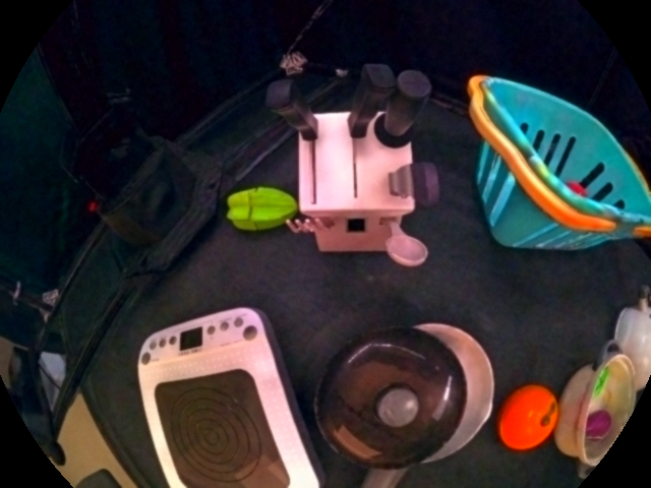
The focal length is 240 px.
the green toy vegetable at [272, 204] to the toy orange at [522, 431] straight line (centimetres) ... 31
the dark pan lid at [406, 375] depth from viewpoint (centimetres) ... 14
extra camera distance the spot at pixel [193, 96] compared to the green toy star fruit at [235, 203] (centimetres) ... 11
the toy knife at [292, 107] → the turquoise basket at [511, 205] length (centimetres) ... 20
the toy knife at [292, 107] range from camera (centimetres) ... 9
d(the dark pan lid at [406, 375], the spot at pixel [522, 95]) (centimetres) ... 31
